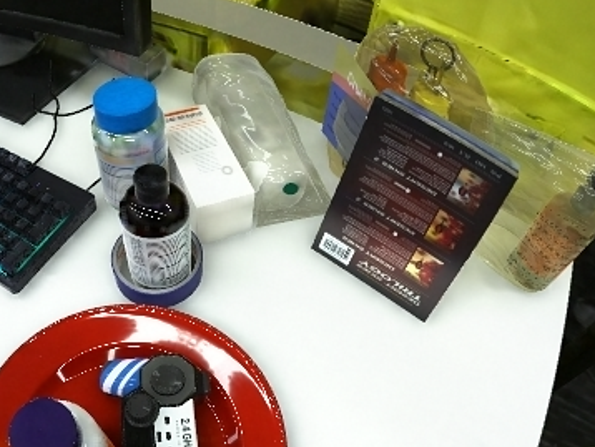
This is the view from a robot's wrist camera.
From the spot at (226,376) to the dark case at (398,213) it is 8.3 in.
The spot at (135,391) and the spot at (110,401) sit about 1.7 in from each other.
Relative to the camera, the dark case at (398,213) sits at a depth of 18.3 in.
